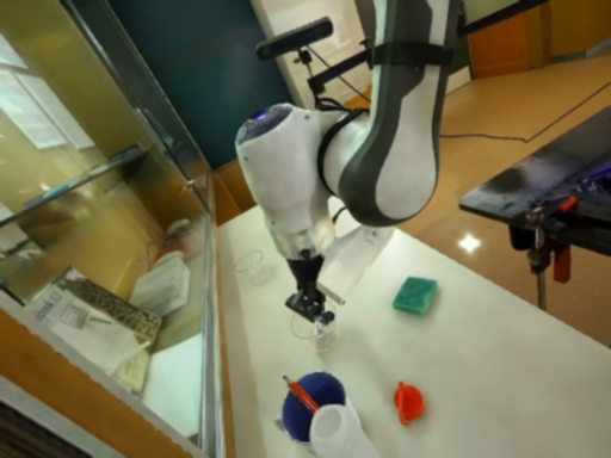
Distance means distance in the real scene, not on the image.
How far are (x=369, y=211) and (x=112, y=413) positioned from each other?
289 millimetres

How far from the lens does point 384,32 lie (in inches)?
8.73

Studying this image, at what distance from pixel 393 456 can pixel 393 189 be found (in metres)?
0.367

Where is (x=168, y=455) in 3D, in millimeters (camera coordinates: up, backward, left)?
(-223, -284, 135)

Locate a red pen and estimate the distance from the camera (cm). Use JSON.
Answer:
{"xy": [306, 402], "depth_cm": 41.7}

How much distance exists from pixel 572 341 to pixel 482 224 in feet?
5.200

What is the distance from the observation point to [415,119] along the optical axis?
0.795 feet

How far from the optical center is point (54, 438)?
0.654 feet

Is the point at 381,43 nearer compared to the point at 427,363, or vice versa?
the point at 381,43

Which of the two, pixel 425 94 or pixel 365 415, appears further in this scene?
pixel 365 415

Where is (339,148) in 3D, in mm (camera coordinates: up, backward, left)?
(83, -296, -35)

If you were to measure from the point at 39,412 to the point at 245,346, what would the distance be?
510 millimetres

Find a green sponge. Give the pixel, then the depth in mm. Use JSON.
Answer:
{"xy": [417, 291], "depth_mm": 575}

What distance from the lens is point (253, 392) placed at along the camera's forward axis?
1.848ft

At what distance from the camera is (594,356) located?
15.18 inches

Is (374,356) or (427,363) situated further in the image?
(374,356)

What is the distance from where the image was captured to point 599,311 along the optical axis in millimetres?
1132

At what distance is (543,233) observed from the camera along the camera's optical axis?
1.647 feet

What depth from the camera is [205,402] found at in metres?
0.425

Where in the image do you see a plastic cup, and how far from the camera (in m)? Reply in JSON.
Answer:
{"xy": [246, 266], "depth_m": 0.910}
